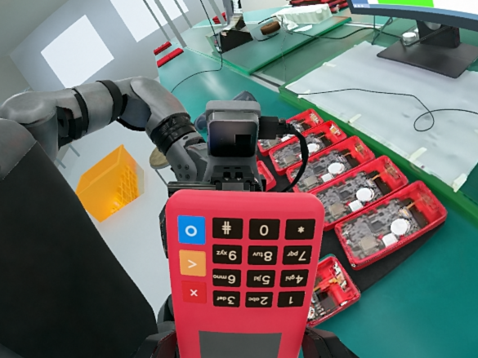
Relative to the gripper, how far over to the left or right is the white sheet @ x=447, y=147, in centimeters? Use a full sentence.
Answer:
The off-center distance of the white sheet @ x=447, y=147 from the gripper centerline is 28 centimeters right.
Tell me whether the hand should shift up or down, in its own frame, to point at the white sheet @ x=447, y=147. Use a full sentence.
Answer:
In the end effector's frame, the vertical direction toward the white sheet @ x=447, y=147 is up.
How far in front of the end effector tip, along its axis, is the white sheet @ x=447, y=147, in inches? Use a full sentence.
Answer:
The gripper's remaining advance to be level with the white sheet @ x=447, y=147 is 6 inches.
